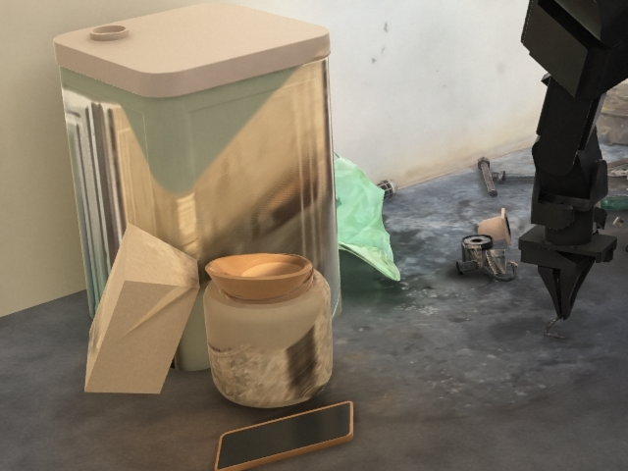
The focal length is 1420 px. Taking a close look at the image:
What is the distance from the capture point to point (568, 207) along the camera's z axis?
64.23 inches

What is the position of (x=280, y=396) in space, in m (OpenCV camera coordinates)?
(-0.037, 0.177, 1.564)

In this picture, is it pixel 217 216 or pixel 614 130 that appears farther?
pixel 614 130

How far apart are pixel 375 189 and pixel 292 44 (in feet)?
1.192

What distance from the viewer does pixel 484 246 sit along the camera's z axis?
1.886 meters

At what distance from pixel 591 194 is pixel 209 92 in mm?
449

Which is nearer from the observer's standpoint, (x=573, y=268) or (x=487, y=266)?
(x=573, y=268)

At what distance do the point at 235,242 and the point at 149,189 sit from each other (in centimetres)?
12.1

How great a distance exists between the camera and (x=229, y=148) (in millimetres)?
1607

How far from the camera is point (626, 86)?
241.0 cm

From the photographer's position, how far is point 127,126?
63.19 inches

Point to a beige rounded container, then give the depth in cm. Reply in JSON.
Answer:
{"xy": [291, 345], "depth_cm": 154.4}

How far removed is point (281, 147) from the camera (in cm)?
165.3

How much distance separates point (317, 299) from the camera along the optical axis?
1554 millimetres

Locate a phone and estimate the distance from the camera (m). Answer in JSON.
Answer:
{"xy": [238, 452], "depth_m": 1.472}

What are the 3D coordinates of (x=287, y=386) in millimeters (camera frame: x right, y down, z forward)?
(-29, 165, 1561)

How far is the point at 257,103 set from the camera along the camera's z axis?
5.299 feet

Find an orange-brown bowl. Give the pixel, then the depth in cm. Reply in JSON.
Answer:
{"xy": [250, 286], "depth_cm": 151.9}

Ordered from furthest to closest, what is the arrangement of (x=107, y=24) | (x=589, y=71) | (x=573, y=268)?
(x=107, y=24) > (x=573, y=268) > (x=589, y=71)

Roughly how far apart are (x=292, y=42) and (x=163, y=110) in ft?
0.582
